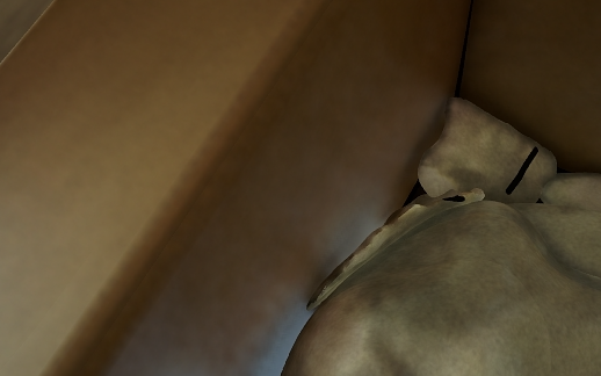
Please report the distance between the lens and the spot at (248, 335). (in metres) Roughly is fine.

0.29

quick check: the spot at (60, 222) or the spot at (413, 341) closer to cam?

spot at (60, 222)

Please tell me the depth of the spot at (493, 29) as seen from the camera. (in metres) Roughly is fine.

0.39

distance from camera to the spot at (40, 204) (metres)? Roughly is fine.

0.21

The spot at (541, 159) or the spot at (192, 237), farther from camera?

spot at (541, 159)

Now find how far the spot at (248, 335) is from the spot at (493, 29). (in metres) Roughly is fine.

0.24

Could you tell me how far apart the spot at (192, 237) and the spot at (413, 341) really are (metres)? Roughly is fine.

0.12

